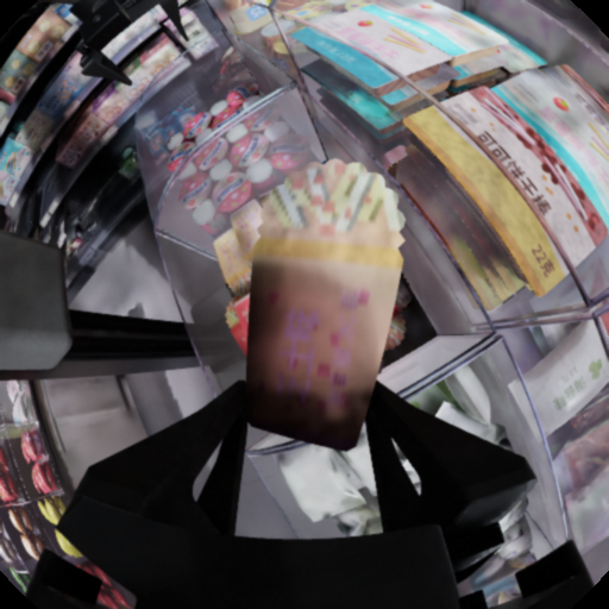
<question>Is the white packet at (322, 497) positioned to the left or right of the gripper in this frame?
A) right
B) left</question>
<answer>A</answer>
<question>Estimate how far the flat rectangular package at (446, 33) sits to the left or right of the gripper tips.
A) right: 11 centimeters
B) left: 11 centimeters</question>
<answer>A</answer>
<question>What advance is still needed to bring the fingertips level with the flat rectangular package at (446, 33)?
A) 11 centimeters
B) 1 centimeter
C) 3 centimeters
D) 6 centimeters</question>
<answer>A</answer>
